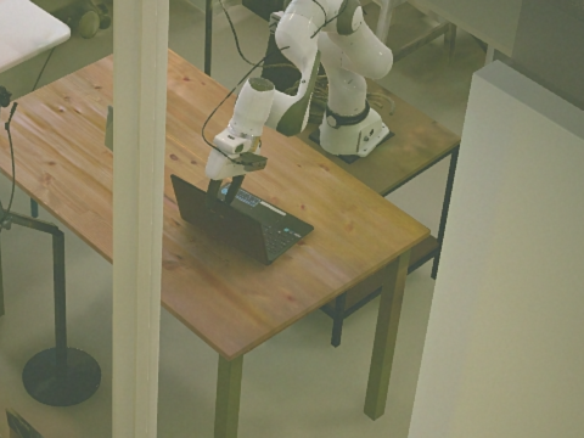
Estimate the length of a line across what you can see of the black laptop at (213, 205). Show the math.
True size ~ 36.5 cm
Edge pixels: (171, 182), (291, 247)
Apparent size = sqrt((291 - 171)**2 + (247 - 182)**2) = 136 px
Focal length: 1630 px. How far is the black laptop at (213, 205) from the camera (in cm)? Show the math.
Distance = focal length * true size / apparent size = 1630 * 36.5 / 136 = 437.5 cm
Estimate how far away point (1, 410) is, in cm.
485.5
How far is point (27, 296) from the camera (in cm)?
522.4
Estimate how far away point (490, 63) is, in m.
2.250
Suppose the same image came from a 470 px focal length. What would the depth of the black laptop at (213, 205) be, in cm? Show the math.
Distance = focal length * true size / apparent size = 470 * 36.5 / 136 = 126.1 cm
